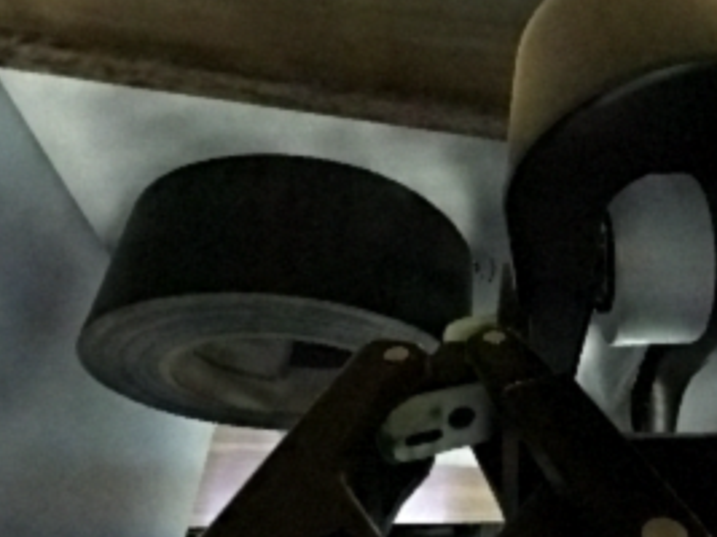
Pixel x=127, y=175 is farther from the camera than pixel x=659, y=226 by 0.127 meters.
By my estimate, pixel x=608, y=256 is 0.115 meters from the camera.
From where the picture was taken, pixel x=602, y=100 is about 0.077 meters away.
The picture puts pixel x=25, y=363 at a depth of 0.235 meters.
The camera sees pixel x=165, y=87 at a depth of 0.199 meters.
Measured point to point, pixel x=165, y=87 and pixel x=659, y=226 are 0.147 meters apart.
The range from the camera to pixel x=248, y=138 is 0.208 meters.
